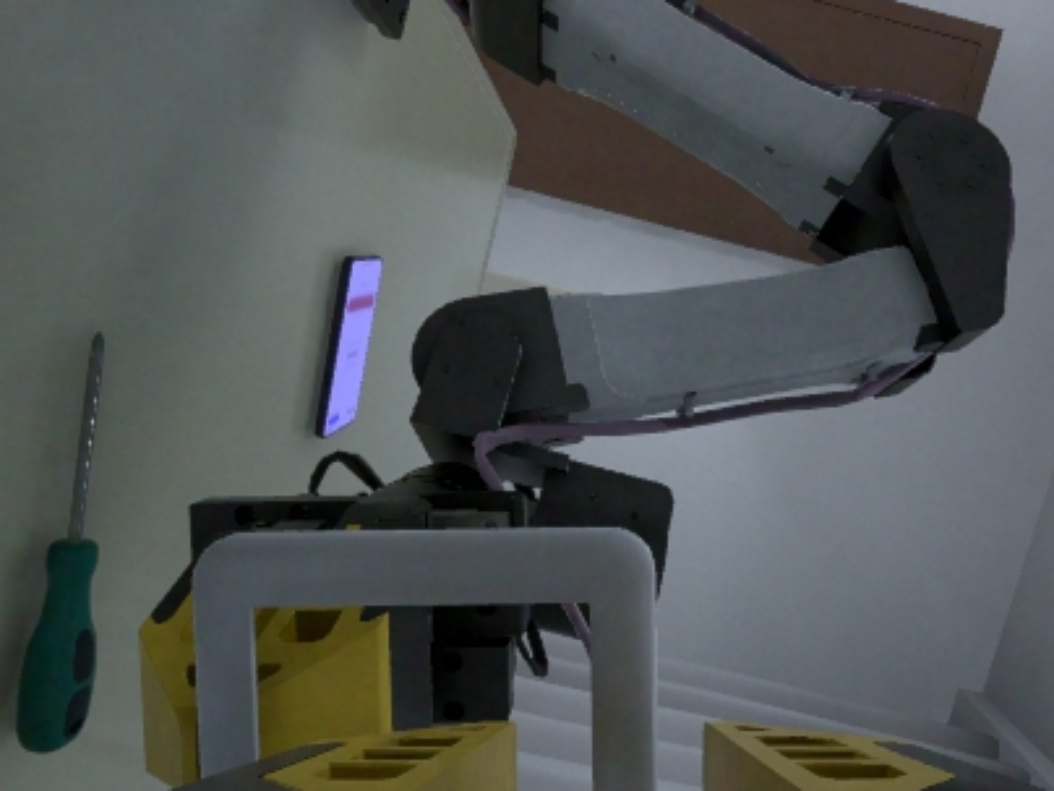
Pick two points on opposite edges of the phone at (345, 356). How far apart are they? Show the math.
Real size ≈ 15.6 cm
Opposite edges: (332, 433), (363, 255)
Size in pixels = √((363 - 332)² + (433 - 255)²) = 181 px
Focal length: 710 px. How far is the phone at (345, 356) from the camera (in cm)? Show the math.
Distance from the camera = focal length · real size / size in pixels = 710 · 15.6 / 181 = 61.2 cm
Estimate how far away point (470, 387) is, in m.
0.295
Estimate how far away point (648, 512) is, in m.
0.306
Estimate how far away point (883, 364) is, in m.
0.352
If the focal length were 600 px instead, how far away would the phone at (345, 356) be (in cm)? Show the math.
Distance from the camera = focal length · real size / size in pixels = 600 · 15.6 / 181 = 51.7 cm
